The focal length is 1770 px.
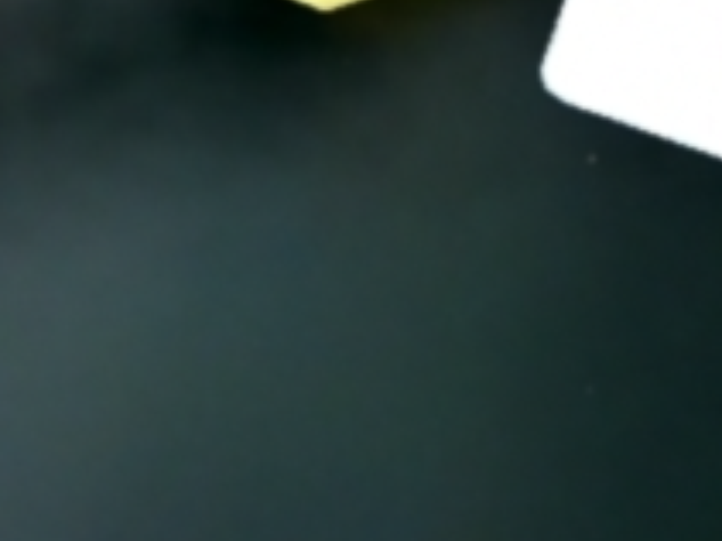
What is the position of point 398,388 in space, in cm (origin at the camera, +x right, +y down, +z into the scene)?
(0.5, 1.7, 25.4)

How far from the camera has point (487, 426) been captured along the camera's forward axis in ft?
0.827

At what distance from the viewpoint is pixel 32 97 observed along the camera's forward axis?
0.848 feet

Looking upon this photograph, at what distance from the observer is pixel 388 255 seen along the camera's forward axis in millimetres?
253

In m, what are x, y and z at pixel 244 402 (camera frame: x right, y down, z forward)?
(-0.017, 0.019, 0.257)

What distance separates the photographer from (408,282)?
0.252m

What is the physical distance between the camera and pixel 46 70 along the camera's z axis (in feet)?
0.846

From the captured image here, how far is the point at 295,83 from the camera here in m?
0.253

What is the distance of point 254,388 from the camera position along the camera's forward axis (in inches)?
10.11

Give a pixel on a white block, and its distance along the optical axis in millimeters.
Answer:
[651, 32], 214 millimeters

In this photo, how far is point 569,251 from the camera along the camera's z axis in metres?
0.249
